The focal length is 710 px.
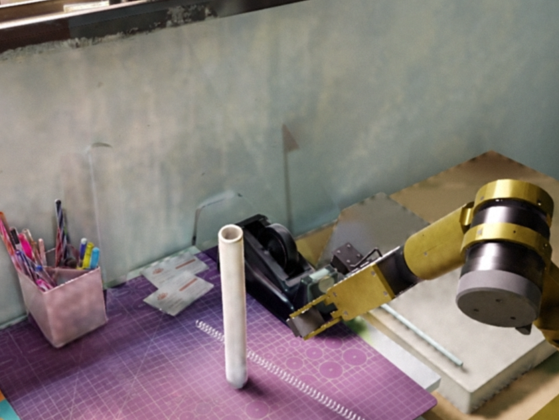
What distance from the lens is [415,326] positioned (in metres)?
1.027

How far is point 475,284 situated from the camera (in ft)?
1.726

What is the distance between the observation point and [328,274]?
960 millimetres

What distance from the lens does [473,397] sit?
0.953 metres

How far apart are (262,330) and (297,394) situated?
0.127 metres

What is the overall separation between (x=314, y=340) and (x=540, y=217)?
0.485 meters

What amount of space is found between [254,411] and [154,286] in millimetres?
289

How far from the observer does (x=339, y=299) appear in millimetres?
751

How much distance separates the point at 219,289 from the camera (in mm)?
1065

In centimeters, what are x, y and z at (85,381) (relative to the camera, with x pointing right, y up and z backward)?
(-24.9, -21.9, -89.9)

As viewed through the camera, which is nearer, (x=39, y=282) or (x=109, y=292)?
(x=39, y=282)

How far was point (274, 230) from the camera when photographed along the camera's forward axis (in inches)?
40.03

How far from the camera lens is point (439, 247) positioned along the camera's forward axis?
635 mm

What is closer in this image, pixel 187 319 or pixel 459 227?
pixel 459 227

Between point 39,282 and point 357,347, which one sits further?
point 357,347

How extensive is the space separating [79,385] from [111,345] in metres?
0.078

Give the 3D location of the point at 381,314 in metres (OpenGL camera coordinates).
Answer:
(0.156, -0.159, -1.077)

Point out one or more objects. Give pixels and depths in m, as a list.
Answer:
- white printed card (182,288): 1.059 m
- pink-orange pen (7,244): 0.919 m
- pink pen holder (79,309): 0.943 m
